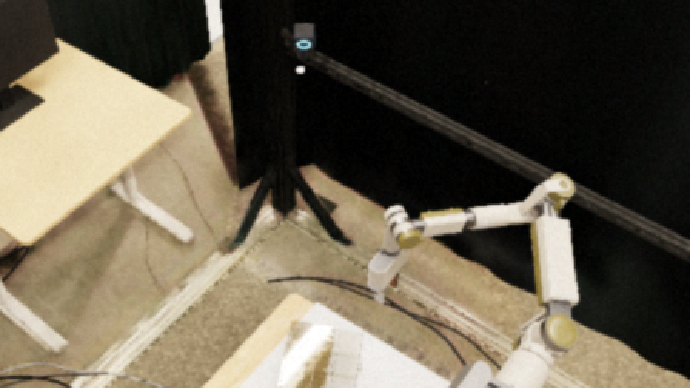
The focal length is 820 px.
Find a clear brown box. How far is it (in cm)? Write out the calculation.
Position in the image: (333, 364)
Edges: (282, 361), (357, 372)
Apparent size = sqrt((357 - 282)**2 + (372 - 361)**2) = 76 px
Physical size ~ 22.1 cm
Depth = focal length * physical size / apparent size = 820 * 22.1 / 76 = 238.4 cm
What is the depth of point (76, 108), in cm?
303.6
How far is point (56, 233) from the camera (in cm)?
361.0
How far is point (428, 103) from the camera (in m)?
3.08
